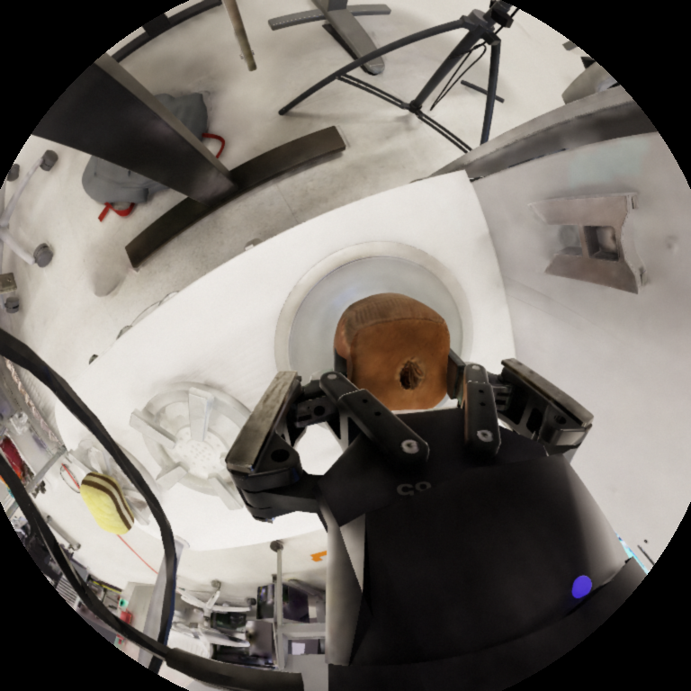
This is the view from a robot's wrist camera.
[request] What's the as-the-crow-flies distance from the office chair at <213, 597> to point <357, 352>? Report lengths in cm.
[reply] 199.6 centimetres
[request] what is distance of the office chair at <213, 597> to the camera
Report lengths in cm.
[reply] 95.2 centimetres
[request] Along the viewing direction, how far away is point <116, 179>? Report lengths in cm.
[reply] 37.9 centimetres
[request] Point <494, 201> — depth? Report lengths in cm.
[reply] 15.7 centimetres
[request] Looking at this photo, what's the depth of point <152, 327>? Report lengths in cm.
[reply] 17.2 centimetres
